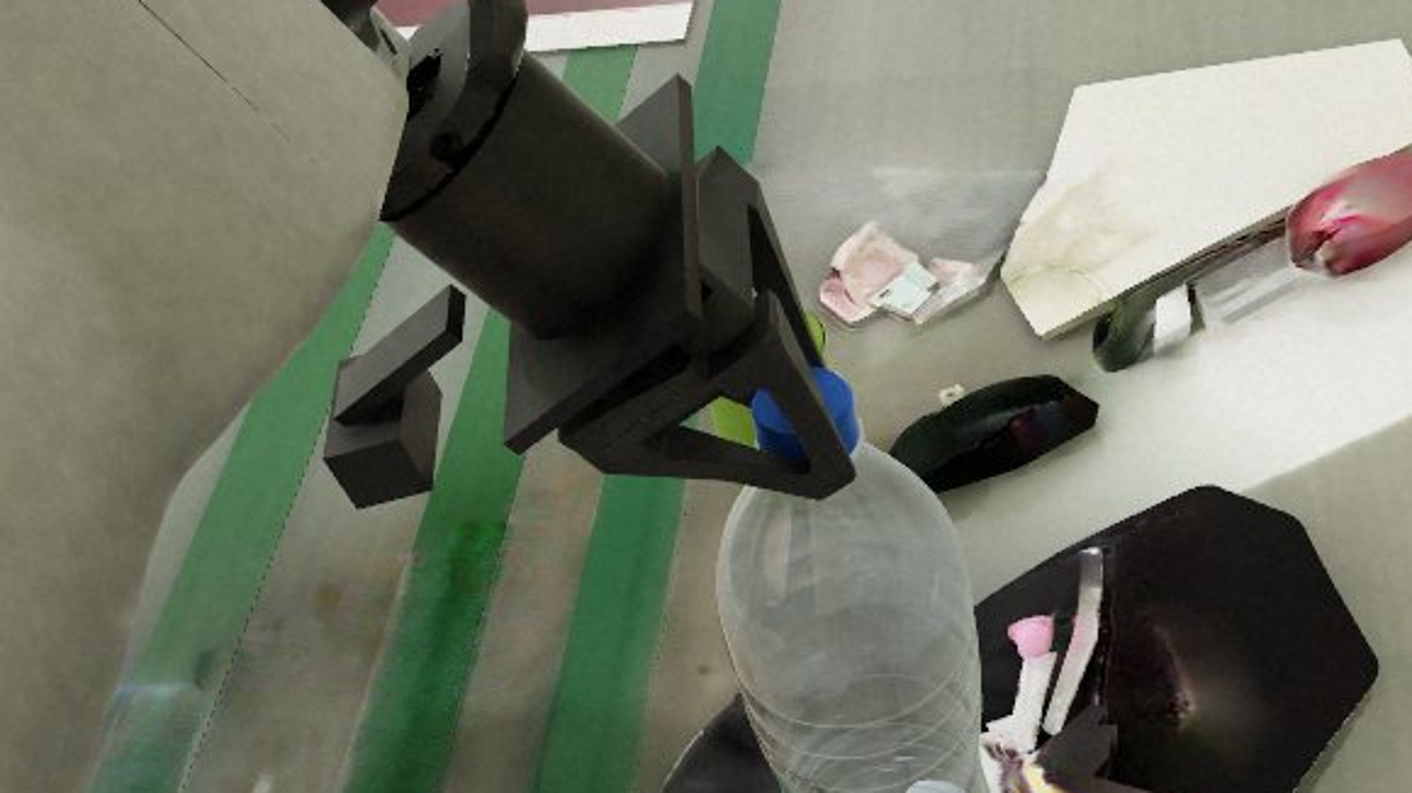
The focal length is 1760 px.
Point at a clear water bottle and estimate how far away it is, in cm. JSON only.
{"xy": [867, 745], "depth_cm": 58.0}
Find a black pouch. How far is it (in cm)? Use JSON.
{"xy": [977, 426], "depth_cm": 97.9}
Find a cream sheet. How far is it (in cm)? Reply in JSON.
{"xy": [1172, 156], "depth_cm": 112.6}
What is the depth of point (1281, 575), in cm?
90.4
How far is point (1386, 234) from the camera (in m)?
1.04
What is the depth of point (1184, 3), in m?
1.26
